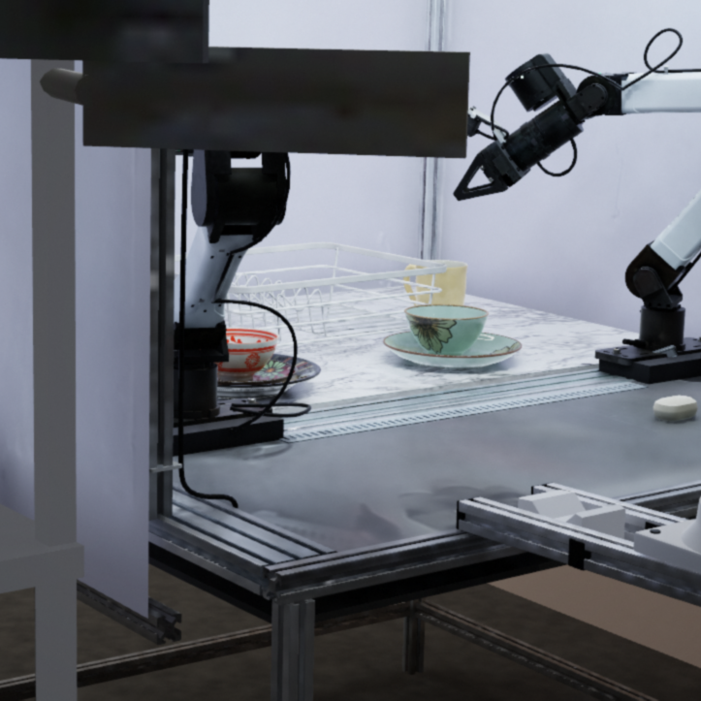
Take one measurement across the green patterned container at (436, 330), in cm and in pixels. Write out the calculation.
True span ≈ 10.4 cm
Edges: (410, 330), (482, 330)
Span in pixels = 482 - 410 = 72 px
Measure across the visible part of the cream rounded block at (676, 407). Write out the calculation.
True span ≈ 5.8 cm
Edges: (653, 411), (696, 404)
Span in pixels = √((696 - 653)² + (411 - 404)²) = 44 px
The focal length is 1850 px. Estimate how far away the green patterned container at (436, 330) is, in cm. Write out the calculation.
Depth = focal length · true span / span in pixels = 1850 · 10.4 / 72 = 267.2 cm
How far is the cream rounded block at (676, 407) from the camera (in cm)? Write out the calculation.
Depth = focal length · true span / span in pixels = 1850 · 5.8 / 44 = 243.9 cm
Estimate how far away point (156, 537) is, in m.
1.890
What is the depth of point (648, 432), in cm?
228.4
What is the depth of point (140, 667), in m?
3.189
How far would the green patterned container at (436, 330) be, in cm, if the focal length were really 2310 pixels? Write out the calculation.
Depth = focal length · true span / span in pixels = 2310 · 10.4 / 72 = 333.7 cm
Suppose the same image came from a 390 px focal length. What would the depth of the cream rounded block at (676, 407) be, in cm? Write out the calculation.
Depth = focal length · true span / span in pixels = 390 · 5.8 / 44 = 51.4 cm
